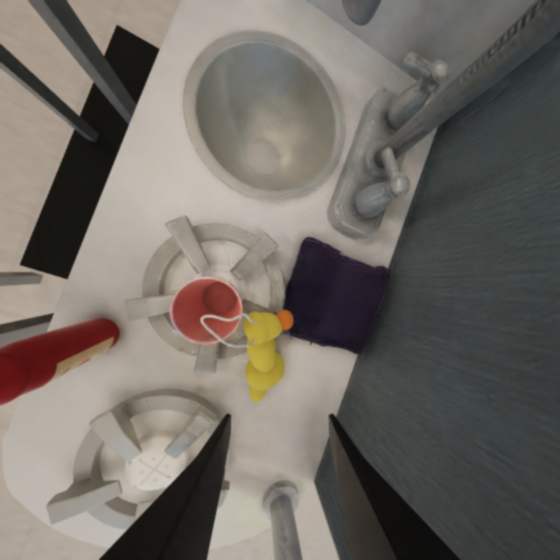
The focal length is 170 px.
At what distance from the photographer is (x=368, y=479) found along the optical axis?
0.06 meters

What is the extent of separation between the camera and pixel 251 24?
0.546 feet

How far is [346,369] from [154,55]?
1063mm

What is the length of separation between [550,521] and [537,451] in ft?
0.08

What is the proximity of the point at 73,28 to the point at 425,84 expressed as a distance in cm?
46.1

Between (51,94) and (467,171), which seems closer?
(467,171)

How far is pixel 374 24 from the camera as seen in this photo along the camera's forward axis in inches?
6.86

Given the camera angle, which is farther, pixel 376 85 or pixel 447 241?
pixel 376 85

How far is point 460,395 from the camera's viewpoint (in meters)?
0.11

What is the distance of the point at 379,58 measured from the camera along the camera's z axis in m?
0.19

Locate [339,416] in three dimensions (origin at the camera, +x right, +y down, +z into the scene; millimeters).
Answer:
(70, 160, 201)

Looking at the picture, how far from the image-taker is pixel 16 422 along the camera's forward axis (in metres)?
0.15

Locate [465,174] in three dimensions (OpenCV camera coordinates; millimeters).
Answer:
(176, -100, 163)

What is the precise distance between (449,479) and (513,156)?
23.3cm

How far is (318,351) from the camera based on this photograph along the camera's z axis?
0.640 feet

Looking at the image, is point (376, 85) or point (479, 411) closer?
point (479, 411)

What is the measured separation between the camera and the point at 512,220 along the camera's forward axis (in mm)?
120
